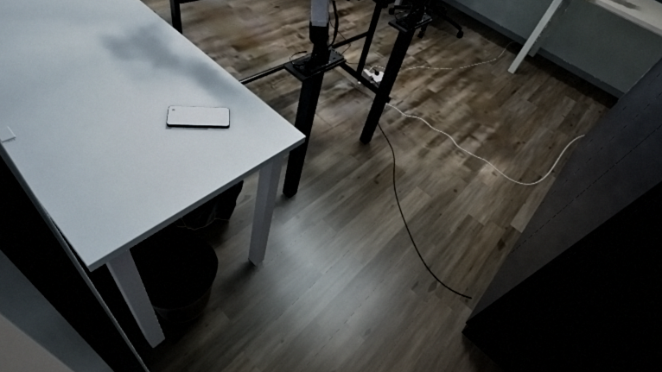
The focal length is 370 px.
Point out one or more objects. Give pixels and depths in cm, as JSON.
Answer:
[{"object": "phone", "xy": [185, 115], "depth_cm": 99.5}, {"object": "bin", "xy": [169, 290], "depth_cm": 146.1}]

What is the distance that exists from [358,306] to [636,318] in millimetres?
919

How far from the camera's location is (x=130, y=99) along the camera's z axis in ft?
3.291

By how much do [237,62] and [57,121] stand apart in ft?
5.490

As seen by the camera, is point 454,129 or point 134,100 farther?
point 454,129

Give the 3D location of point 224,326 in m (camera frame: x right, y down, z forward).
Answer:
(-0.405, 0.524, 1.433)

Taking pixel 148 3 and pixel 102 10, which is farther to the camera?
pixel 148 3

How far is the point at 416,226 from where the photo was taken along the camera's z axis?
6.276ft

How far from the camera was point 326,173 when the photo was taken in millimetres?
2005

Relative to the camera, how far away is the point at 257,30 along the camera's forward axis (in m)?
2.732

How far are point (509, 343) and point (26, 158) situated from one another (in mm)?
1633

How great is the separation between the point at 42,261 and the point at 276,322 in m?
1.119

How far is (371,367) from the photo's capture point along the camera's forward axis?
1.455m

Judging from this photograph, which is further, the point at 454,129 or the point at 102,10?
the point at 454,129

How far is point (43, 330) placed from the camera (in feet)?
1.809

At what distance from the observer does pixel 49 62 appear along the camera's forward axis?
1.026 metres

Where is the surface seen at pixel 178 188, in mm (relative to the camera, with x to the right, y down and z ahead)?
(-354, 2, 864)

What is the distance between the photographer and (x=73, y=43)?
1.093 meters
